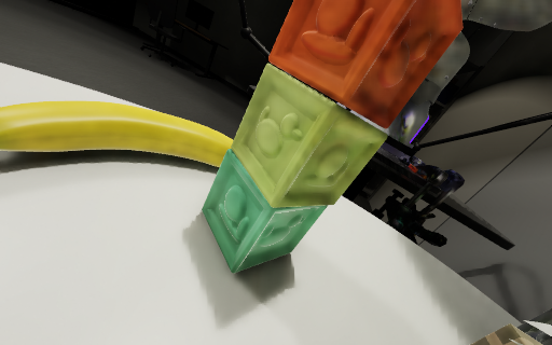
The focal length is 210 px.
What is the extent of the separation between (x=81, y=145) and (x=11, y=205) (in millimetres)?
47

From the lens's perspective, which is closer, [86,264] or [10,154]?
[86,264]

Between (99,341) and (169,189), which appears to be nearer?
(99,341)

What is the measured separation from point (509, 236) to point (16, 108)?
64.03 inches

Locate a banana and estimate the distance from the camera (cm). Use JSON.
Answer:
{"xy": [84, 123], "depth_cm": 12.5}

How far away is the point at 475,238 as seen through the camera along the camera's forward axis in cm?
117.3

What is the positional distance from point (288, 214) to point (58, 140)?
0.454ft

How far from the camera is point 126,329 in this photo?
81 mm

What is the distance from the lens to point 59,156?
13.1 cm

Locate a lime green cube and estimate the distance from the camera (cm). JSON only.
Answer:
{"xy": [290, 168], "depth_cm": 8.9}

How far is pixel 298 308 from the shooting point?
12.3cm

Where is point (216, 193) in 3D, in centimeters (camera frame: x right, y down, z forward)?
(-4.0, 1.4, 14.0)

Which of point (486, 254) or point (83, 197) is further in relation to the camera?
point (486, 254)

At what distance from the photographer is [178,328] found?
0.09 meters

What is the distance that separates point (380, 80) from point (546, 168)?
1.63 m

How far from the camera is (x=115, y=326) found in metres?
0.08

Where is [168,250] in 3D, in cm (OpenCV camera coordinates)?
(-5.9, 4.3, 11.5)

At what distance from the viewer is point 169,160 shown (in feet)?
0.60

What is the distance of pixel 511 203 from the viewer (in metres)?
1.10
